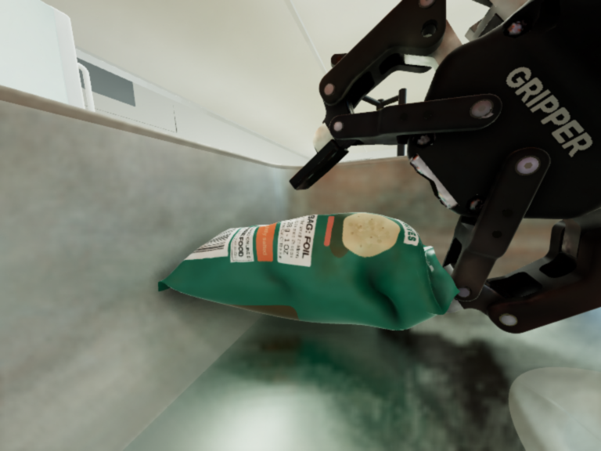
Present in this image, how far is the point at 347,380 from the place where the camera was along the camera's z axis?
0.081 meters

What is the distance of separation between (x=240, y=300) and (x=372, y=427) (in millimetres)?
75

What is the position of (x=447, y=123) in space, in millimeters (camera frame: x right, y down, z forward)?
(60, -42, 82)

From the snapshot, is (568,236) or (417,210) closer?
(568,236)

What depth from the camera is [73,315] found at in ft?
0.265

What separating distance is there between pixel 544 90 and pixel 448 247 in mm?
162

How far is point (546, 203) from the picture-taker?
78 mm

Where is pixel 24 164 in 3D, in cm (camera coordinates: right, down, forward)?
(-10.0, -2.2, 7.2)

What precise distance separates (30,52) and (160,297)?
1.400 m

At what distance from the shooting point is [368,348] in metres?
0.098

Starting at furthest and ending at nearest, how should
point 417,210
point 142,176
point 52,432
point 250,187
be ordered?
1. point 417,210
2. point 250,187
3. point 142,176
4. point 52,432

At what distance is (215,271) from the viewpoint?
0.106 metres

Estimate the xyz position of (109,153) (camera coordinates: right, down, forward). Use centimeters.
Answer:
(-9.0, -3.4, 9.5)

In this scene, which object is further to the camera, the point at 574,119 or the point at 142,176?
the point at 142,176

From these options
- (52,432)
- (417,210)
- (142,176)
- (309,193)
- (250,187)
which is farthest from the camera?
(309,193)

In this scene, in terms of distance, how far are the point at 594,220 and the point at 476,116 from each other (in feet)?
0.198

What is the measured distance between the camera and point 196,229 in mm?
136

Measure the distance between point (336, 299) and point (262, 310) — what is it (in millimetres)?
45

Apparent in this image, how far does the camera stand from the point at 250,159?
0.195 m

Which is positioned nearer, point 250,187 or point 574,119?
point 574,119

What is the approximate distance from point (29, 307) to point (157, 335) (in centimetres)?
4.5

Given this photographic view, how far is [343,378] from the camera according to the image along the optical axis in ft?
0.270

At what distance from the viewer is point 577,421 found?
0.224 feet
